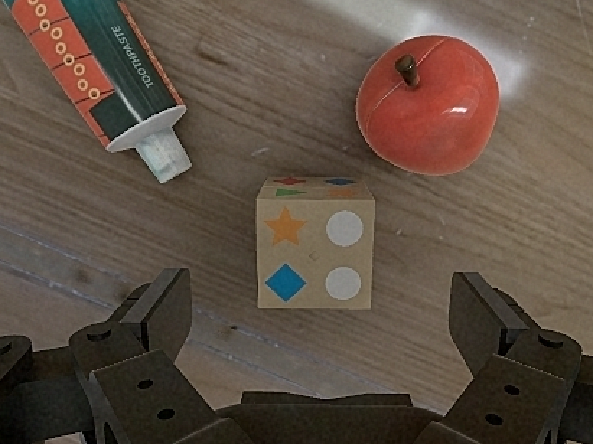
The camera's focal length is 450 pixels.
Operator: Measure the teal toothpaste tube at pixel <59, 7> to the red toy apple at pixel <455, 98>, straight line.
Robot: 15.6 centimetres
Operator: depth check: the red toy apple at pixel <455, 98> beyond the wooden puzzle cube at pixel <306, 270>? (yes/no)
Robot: No
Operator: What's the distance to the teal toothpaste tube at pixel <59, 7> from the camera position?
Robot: 17.4 centimetres
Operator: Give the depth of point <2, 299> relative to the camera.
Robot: 25.3 centimetres
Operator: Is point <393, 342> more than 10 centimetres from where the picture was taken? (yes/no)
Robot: Yes
